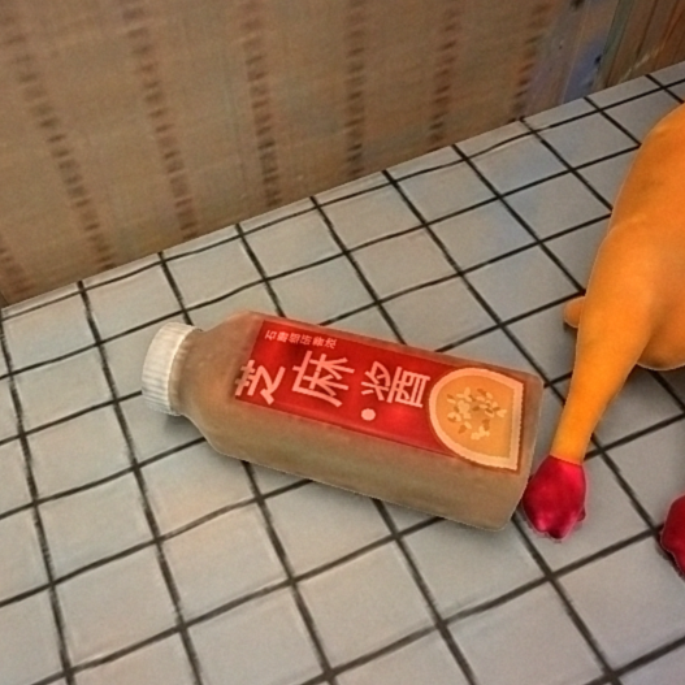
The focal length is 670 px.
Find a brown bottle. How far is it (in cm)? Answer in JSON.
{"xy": [299, 390], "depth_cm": 26.0}
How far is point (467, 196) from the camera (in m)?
0.382
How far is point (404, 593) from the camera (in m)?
0.266
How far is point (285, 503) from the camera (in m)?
0.292
